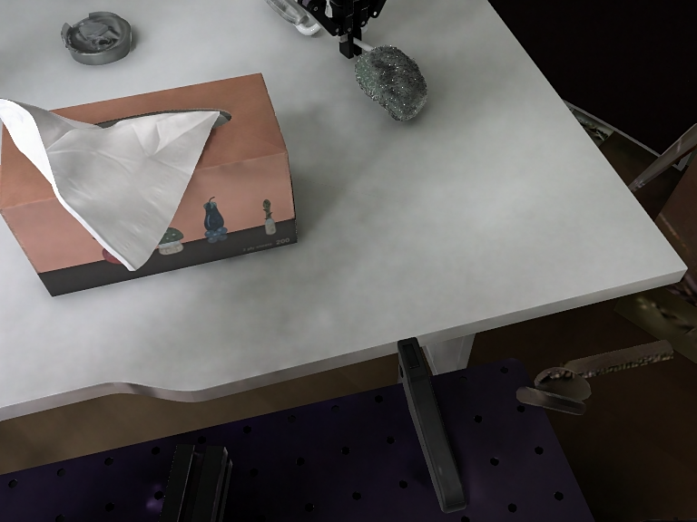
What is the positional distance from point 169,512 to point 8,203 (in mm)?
294

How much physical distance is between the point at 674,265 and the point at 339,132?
0.38 m

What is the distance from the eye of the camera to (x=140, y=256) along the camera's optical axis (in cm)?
49.5

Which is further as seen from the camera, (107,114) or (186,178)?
(107,114)

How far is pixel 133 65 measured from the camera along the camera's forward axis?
844 millimetres

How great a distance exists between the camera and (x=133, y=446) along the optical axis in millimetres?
440

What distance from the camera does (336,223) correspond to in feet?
2.23

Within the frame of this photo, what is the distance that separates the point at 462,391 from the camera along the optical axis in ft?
1.50

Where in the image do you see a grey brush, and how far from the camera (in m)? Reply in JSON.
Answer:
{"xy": [399, 86], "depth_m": 0.738}

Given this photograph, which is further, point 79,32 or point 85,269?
point 79,32

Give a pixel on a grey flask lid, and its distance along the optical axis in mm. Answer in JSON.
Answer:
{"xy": [95, 43], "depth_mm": 845}

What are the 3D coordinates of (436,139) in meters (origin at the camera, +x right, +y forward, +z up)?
(0.098, 0.755, 0.137)

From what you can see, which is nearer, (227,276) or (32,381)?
(32,381)

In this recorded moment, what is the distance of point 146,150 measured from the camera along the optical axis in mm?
534

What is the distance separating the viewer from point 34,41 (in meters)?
0.88

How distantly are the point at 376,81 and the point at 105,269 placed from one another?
351mm

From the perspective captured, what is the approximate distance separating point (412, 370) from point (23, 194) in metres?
0.34

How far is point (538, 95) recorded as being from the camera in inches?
31.51

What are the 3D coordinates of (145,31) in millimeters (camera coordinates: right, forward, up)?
(-269, 890, 305)
